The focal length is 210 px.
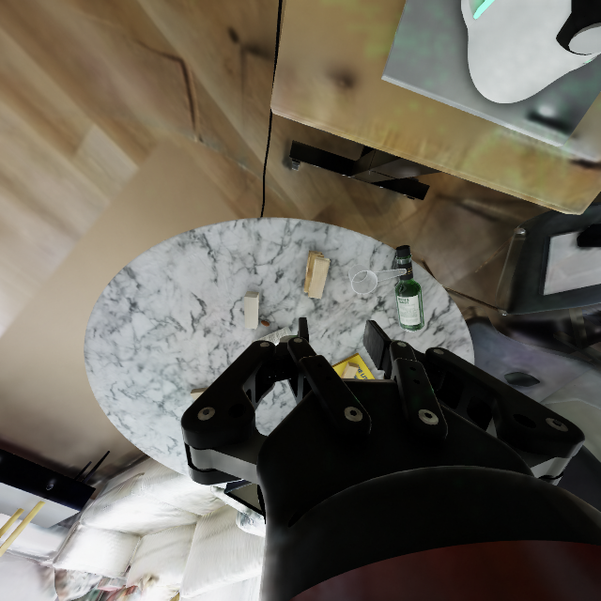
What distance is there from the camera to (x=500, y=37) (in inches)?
9.23

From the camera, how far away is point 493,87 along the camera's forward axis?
0.272 meters

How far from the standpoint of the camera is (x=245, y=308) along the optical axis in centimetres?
42.9

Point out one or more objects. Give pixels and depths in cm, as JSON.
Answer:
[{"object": "green sauce bottle", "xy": [408, 312], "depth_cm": 41.3}, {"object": "clear measuring cup", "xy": [360, 281], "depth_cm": 43.0}, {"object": "wooden block", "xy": [315, 285], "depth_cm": 38.8}]

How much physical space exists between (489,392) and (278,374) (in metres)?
0.097

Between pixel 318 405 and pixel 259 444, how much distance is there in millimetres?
24

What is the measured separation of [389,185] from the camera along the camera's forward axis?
87.7 cm

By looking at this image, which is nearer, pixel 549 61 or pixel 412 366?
pixel 412 366

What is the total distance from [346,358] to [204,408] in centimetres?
48.6

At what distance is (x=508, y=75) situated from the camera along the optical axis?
9.94 inches

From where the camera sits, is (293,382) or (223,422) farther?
(293,382)

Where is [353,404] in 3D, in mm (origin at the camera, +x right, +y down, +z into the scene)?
(18, 36, 73)

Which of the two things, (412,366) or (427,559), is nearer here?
(427,559)

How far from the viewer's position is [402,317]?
0.429 meters

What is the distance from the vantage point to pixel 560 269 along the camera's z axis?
709 millimetres

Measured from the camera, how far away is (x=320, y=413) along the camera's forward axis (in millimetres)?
77

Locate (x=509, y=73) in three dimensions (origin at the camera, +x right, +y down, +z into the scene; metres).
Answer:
(0.247, -0.269, 0.250)

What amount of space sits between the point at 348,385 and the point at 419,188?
1051mm
